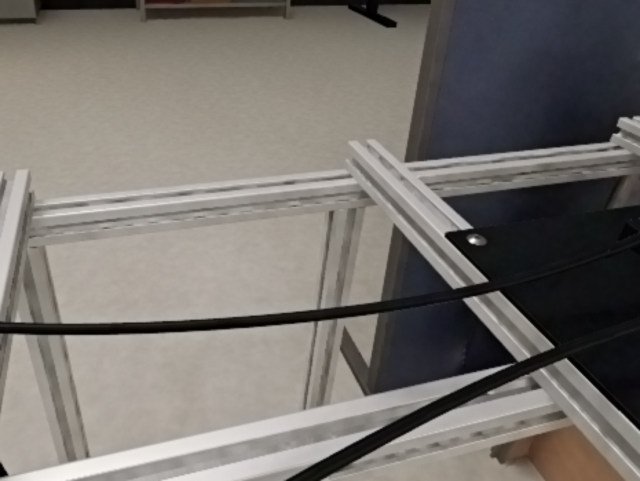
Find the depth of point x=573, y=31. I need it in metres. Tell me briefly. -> Roughly 0.709 meters.
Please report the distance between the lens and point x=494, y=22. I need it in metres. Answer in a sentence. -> Point x=494, y=22 sits about 0.655 meters away.
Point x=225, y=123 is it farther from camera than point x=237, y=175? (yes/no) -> Yes.
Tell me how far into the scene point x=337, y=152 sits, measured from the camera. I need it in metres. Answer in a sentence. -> It's roughly 1.804 meters from the lens.
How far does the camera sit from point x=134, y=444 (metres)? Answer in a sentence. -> Point x=134, y=444 sits about 0.831 meters away.
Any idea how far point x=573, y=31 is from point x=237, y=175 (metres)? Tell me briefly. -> About 1.072 meters.
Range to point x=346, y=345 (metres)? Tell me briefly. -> Looks like 1.050 meters.
